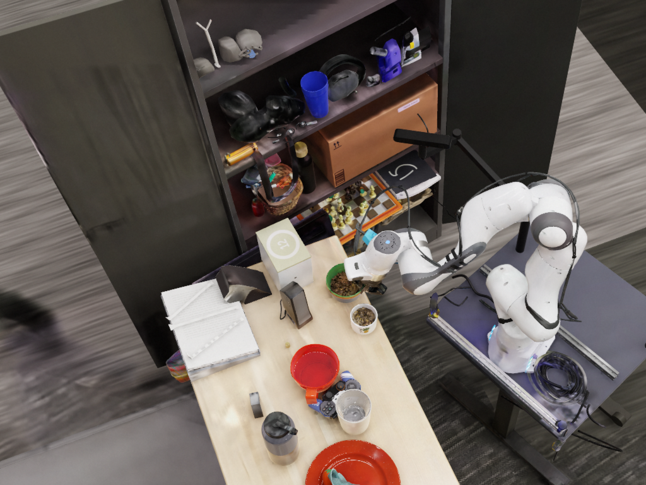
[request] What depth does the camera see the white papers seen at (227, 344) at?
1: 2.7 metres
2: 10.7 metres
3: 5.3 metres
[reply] 1
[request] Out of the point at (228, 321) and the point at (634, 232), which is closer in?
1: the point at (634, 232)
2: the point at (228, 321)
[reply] 2
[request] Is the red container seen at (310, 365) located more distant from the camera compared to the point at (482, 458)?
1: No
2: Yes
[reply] 1
